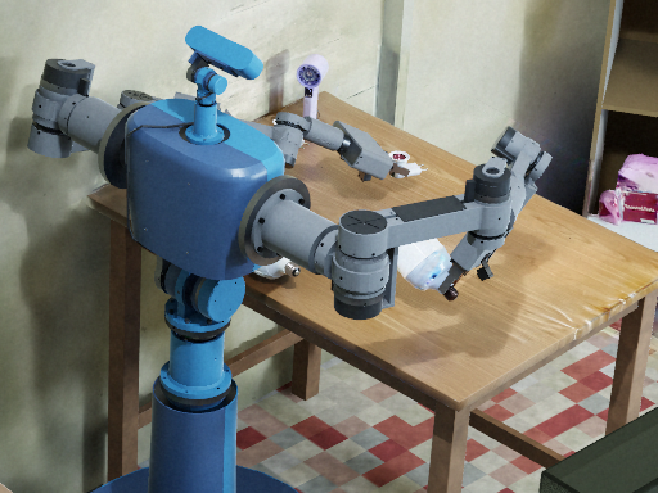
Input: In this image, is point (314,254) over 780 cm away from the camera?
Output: No.
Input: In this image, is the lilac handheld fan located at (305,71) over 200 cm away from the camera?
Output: Yes.
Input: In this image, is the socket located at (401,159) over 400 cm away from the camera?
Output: Yes.
